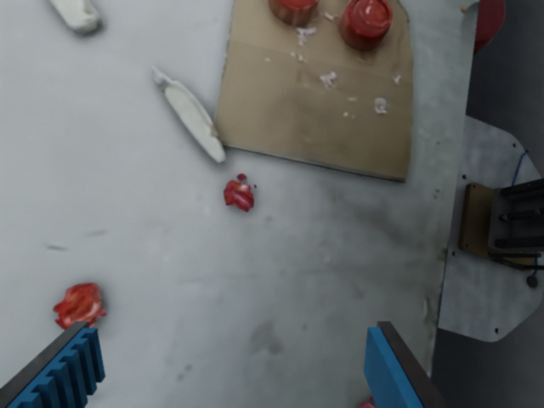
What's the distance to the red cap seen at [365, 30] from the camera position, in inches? 8.7 inches
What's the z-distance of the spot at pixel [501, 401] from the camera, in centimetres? 105.2 centimetres
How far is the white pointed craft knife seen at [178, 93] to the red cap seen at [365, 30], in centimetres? 14.8 centimetres
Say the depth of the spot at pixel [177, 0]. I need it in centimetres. 21.4 centimetres
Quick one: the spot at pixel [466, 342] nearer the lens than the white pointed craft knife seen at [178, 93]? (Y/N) N
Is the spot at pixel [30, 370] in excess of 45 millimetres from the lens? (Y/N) Y
